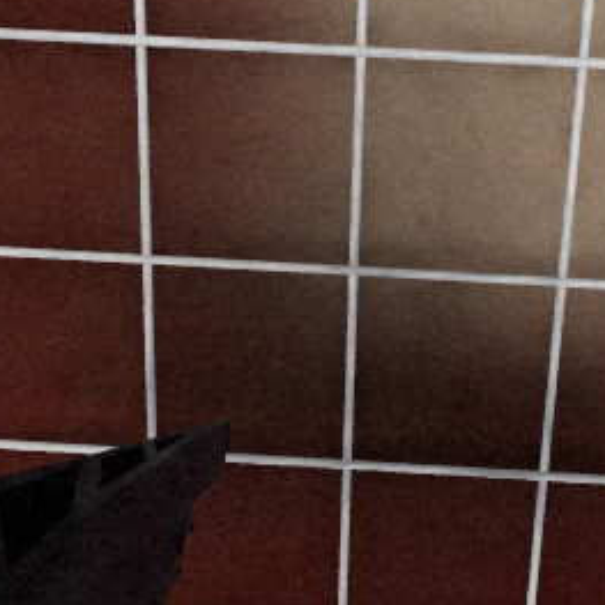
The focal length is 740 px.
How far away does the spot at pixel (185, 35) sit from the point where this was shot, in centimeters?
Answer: 17.3
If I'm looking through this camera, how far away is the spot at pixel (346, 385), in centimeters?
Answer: 18.5
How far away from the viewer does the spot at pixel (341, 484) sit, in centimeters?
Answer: 19.4
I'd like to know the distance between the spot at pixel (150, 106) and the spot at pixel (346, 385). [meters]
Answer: 0.080
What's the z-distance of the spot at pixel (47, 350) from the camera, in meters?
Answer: 0.198
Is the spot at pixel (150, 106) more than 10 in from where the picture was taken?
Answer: no
